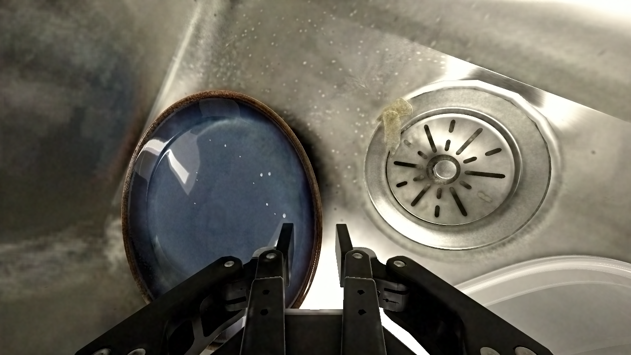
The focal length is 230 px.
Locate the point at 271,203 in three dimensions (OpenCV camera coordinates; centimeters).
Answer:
(-3.7, 2.2, 19.5)

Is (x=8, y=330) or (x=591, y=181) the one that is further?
(x=8, y=330)

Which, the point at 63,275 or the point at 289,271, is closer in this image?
the point at 289,271

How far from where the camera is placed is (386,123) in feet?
0.596

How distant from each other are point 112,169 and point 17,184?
62mm

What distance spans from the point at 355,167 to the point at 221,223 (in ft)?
0.429

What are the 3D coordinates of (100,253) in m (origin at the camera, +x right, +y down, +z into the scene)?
(-0.239, 0.085, 0.258)

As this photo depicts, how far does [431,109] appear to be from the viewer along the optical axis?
171 mm

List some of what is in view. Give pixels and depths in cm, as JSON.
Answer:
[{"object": "metal sink strainer", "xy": [449, 187], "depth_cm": 18.2}]

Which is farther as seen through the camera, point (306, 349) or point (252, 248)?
point (252, 248)

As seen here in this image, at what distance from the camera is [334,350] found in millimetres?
69

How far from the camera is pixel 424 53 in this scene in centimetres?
16.6

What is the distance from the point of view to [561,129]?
0.141 metres

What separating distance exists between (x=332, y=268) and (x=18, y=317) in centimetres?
26.1

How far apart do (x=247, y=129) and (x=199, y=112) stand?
55 millimetres

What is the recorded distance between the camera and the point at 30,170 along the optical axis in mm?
190

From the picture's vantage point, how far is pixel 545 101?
0.142m

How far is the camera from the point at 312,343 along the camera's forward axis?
7.1 centimetres
